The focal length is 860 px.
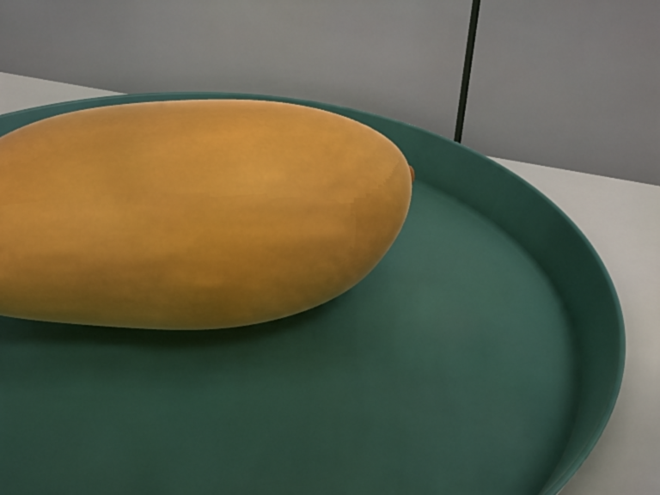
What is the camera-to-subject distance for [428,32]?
324 mm

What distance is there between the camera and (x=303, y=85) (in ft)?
1.151

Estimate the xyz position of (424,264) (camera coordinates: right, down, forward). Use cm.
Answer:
(2.8, 0.5, 25.8)

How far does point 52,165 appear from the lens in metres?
0.192

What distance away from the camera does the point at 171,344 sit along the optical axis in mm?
220

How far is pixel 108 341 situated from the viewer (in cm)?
22.0

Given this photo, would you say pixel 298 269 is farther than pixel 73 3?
No

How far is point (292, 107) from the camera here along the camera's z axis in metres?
0.216

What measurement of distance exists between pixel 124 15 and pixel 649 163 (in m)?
0.220

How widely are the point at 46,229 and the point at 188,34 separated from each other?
0.188m

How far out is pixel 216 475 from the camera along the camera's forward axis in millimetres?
183

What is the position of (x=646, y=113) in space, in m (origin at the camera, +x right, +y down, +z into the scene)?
(0.116, -0.049, 0.315)

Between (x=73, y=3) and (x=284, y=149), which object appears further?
(x=73, y=3)

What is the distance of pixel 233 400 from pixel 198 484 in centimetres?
2.7

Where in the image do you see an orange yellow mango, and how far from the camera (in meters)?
[252,227], 0.193 meters

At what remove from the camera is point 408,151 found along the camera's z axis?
0.304m
